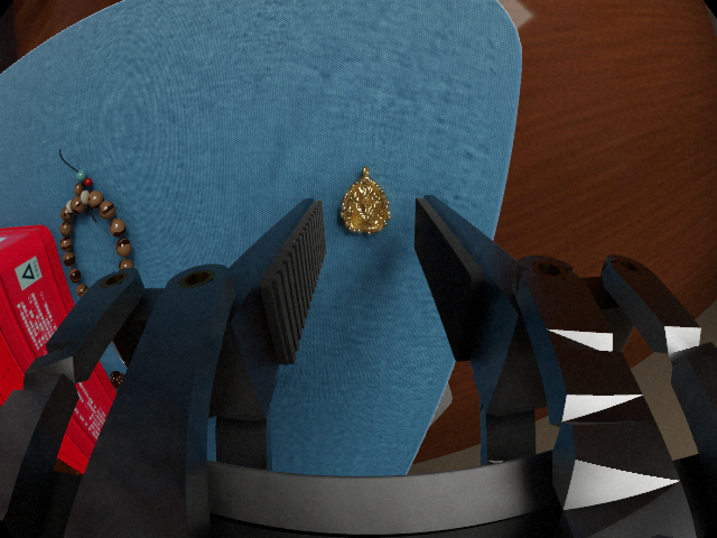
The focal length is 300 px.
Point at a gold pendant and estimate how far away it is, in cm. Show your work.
Location: (362, 213)
Edges: (349, 186), (380, 231)
Apparent size = √((380 - 349)² + (231 - 186)²) = 55 px
Real size ≈ 2.3 cm
Distance from the camera = focal length × real size / apparent size = 300 × 2.3 / 55 = 12.5 cm
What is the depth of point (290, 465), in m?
0.22
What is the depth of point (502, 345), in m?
0.04
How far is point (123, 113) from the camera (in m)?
0.10
